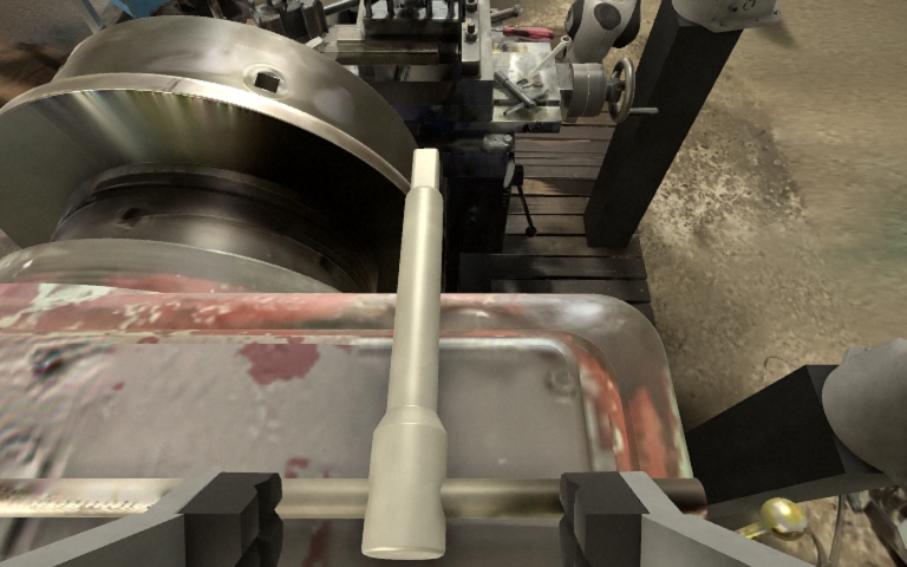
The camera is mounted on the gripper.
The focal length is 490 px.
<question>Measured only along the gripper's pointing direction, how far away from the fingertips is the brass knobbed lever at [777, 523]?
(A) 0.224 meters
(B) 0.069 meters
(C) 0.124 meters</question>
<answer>(A) 0.224 meters</answer>
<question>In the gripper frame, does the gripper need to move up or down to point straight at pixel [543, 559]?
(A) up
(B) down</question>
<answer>(B) down</answer>
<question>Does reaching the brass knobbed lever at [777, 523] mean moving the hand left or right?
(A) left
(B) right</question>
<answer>(B) right</answer>
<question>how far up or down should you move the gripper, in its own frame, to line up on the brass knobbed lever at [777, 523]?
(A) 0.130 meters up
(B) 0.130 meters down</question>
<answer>(B) 0.130 meters down</answer>
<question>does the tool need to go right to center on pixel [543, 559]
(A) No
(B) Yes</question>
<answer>(B) Yes</answer>
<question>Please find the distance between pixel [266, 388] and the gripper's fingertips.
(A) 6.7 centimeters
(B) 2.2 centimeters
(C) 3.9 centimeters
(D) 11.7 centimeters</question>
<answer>(D) 11.7 centimeters</answer>
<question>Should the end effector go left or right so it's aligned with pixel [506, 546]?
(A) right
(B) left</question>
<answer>(A) right</answer>
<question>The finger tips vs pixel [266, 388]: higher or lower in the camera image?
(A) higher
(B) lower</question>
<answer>(B) lower</answer>
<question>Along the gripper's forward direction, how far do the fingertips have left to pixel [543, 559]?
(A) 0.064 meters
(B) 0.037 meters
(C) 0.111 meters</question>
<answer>(A) 0.064 meters</answer>
